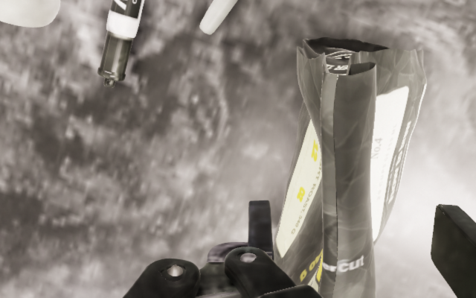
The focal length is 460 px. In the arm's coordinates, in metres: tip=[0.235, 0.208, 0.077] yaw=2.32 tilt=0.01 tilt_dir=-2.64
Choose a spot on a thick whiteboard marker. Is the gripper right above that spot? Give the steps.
Thick whiteboard marker: pixel (120, 18)
Spot straight below the gripper: (345, 216)
Offset right in the image: about -0.109 m
Offset up in the image: about 0.070 m
Image right, in the arm's axes = (cos(yaw), sin(yaw)) = (cos(2.32), sin(2.32)) = (-0.681, 0.732)
Image up, in the arm's axes = (-sin(yaw), cos(yaw)) = (-0.732, -0.681)
Move = offset right * image right + offset up * image up = -0.109 * (-0.681, 0.732) + 0.070 * (-0.732, -0.681) = (0.023, -0.127) m
Target = tip + move = (0.235, 0.208) + (0.023, -0.127) = (0.258, 0.081) m
Distance to move = sqrt(0.023^2 + (-0.127)^2) = 0.129 m
Lined up (within 0.02 m)? 0.129 >= 0.02, so no
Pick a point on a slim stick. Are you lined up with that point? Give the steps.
Slim stick: pixel (213, 16)
Spot straight below the gripper: (345, 216)
Offset right in the image: about -0.059 m
Offset up in the image: about 0.072 m
Image right, in the arm's axes = (cos(yaw), sin(yaw)) = (cos(2.32), sin(2.32)) = (-0.681, 0.732)
Image up, in the arm's axes = (-sin(yaw), cos(yaw)) = (-0.732, -0.681)
Move = offset right * image right + offset up * image up = -0.059 * (-0.681, 0.732) + 0.072 * (-0.732, -0.681) = (-0.013, -0.092) m
Target = tip + move = (0.235, 0.208) + (-0.013, -0.092) = (0.222, 0.116) m
Distance to move = sqrt((-0.013)^2 + (-0.092)^2) = 0.093 m
Lined up (within 0.02 m)? 0.093 >= 0.02, so no
